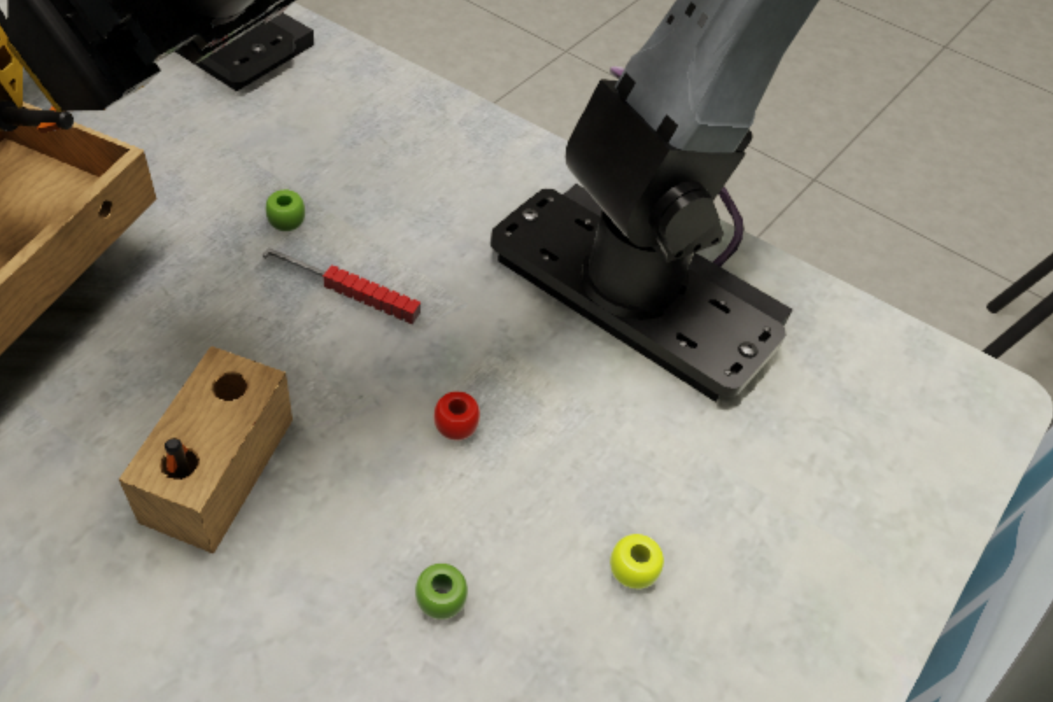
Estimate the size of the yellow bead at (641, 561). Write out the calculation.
Real size ≈ 2.9 cm
Edges: (609, 561), (664, 561)
Size in the image = 664 − 609 = 55 px
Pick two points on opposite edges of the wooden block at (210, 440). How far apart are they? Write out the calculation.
Real size ≈ 11.1 cm
Edges: (157, 531), (257, 362)
Size in the image = √((257 − 157)² + (531 − 362)²) = 196 px
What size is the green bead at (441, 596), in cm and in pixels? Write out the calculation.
Real size ≈ 2.9 cm
Edges: (441, 563), (441, 619)
Size in the image = 619 − 563 = 56 px
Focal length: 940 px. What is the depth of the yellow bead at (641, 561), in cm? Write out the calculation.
Distance = focal length × real size / size in the image = 940 × 2.9 / 55 = 49.6 cm
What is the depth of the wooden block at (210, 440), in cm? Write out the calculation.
Distance = focal length × real size / size in the image = 940 × 11.1 / 196 = 53.2 cm
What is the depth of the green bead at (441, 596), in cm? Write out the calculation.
Distance = focal length × real size / size in the image = 940 × 2.9 / 56 = 48.7 cm
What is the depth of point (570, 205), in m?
0.674
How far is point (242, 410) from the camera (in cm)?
53.2
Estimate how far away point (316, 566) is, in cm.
53.1
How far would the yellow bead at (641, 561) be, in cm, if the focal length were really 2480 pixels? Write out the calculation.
Distance = focal length × real size / size in the image = 2480 × 2.9 / 55 = 130.8 cm
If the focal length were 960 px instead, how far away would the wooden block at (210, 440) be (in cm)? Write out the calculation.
Distance = focal length × real size / size in the image = 960 × 11.1 / 196 = 54.4 cm
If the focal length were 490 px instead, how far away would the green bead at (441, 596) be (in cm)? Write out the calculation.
Distance = focal length × real size / size in the image = 490 × 2.9 / 56 = 25.4 cm
